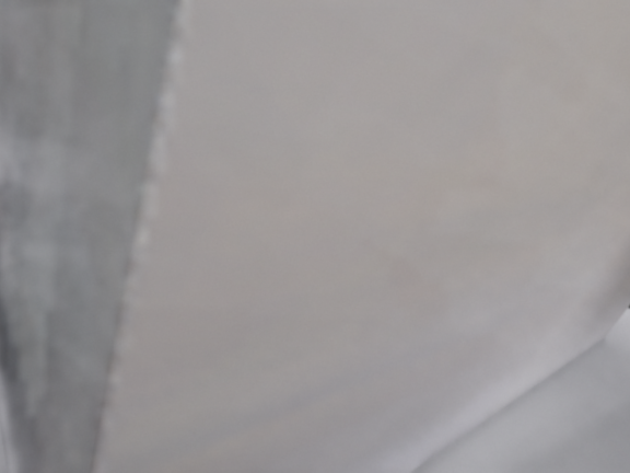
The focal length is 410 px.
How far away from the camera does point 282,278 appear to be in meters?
0.08

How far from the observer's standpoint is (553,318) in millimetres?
260

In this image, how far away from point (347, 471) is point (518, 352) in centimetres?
13.6

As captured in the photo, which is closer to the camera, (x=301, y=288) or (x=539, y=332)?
(x=301, y=288)

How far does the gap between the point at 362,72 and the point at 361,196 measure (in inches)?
0.92

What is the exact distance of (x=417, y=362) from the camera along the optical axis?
0.15 m

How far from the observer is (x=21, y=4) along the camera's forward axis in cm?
11.0

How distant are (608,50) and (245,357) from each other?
0.393 feet

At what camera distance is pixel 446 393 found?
19.8cm

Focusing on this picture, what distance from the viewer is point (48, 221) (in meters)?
0.09

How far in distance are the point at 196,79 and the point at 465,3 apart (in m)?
0.05

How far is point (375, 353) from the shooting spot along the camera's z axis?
12.3cm

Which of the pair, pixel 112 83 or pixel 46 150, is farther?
pixel 46 150

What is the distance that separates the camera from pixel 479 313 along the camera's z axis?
165 mm

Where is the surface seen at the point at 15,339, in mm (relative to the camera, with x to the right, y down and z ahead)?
(-104, 36, 136)

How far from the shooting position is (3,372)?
163mm

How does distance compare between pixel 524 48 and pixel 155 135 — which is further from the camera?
pixel 524 48

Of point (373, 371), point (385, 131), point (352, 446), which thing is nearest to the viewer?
point (385, 131)

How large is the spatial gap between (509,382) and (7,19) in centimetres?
32.1

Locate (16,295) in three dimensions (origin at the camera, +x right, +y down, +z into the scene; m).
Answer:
(-0.100, 0.020, 0.131)

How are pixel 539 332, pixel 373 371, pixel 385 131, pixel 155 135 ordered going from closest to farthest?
1. pixel 155 135
2. pixel 385 131
3. pixel 373 371
4. pixel 539 332

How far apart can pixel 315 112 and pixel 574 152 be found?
112 millimetres

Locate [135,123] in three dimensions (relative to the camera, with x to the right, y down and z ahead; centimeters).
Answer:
(-2.4, -1.5, 5.2)
